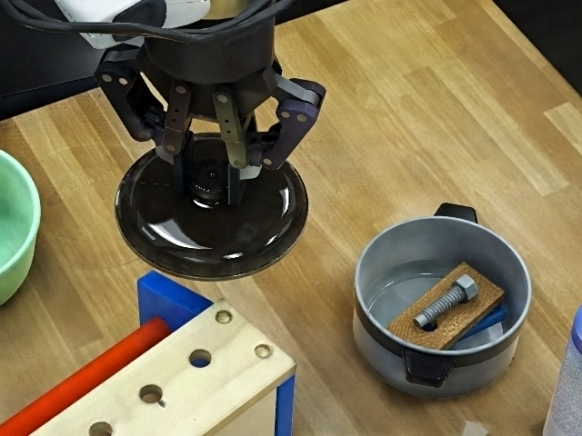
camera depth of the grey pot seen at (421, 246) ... 1.20 metres
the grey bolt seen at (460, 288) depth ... 1.16 metres
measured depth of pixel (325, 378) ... 1.15 metres
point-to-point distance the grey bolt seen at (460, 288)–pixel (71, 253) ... 0.29 metres
